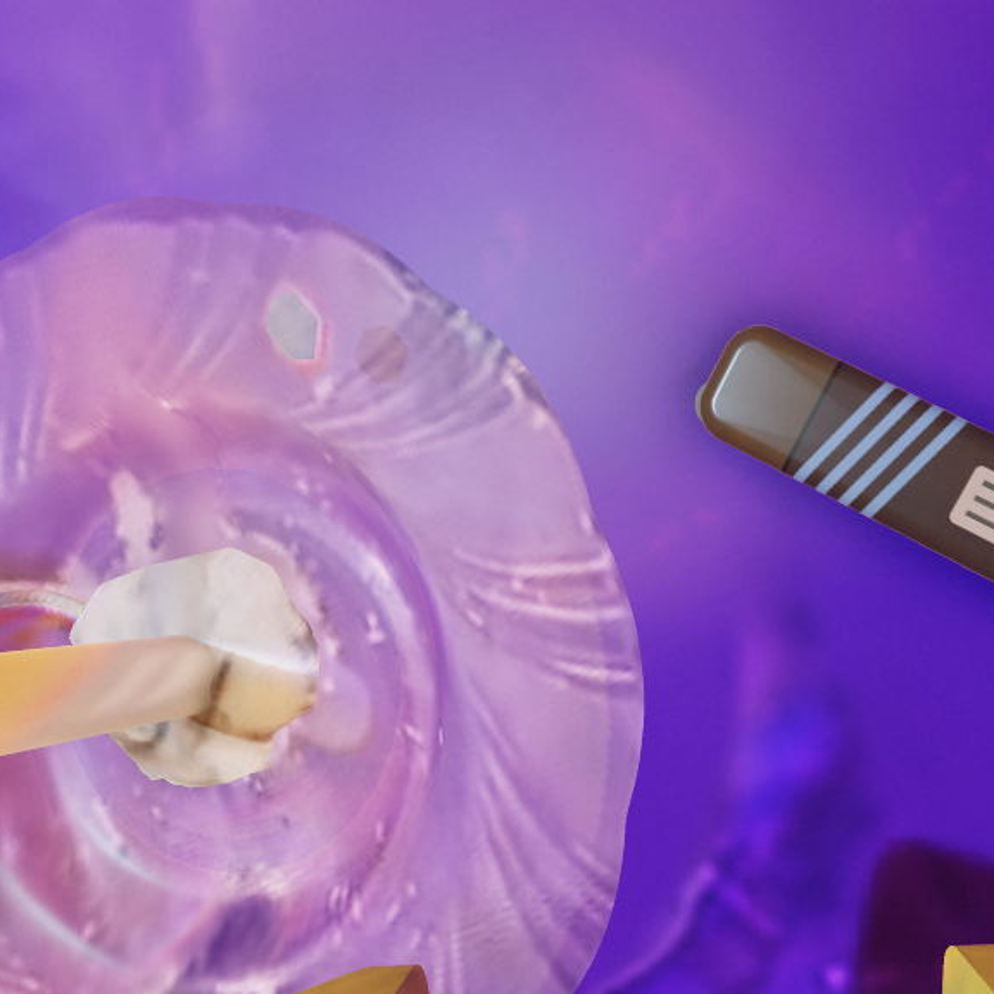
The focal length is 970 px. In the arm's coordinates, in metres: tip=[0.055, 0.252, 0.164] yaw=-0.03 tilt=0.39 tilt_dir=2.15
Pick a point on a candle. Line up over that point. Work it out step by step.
Candle: pixel (216, 660)
Where the gripper would land: (786, 741)
Gap right in the image ≈ -0.111 m
Gap up in the image ≈ 0.018 m
Image right, in the arm's axes = (cos(yaw), sin(yaw)) = (cos(-0.03), sin(-0.03)) = (1.000, -0.030)
Image up, in the arm's axes = (-sin(yaw), cos(yaw)) = (0.030, 1.000)
Move = gap right · image right + gap up · image up = -0.111 · (1.000, -0.030) + 0.018 · (0.030, 1.000) = (-0.110, 0.021) m
Goal = tip + move = (0.055, 0.252) + (-0.110, 0.021) = (-0.055, 0.273) m
Distance to move = √((-0.110)² + 0.021²) = 0.112 m
Lined up before the move (within 0.02 m)? 0.112 ≥ 0.02, so no
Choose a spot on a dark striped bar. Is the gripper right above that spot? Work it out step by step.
Dark striped bar: pixel (803, 387)
Where the gripper would land: (786, 741)
Gap right in the image ≈ 0.007 m
Gap up in the image ≈ 0.063 m
Image right, in the arm's axes = (cos(yaw), sin(yaw)) = (cos(-0.03), sin(-0.03)) = (1.000, -0.030)
Image up, in the arm's axes = (-sin(yaw), cos(yaw)) = (0.030, 1.000)
Move = gap right · image right + gap up · image up = 0.007 · (1.000, -0.030) + 0.063 · (0.030, 1.000) = (0.009, 0.063) m
Goal = tip + move = (0.055, 0.252) + (0.009, 0.063) = (0.064, 0.315) m
Distance to move = √(0.009² + 0.063²) = 0.064 m
Lined up (within 0.02 m)? 0.064 ≥ 0.02, so no
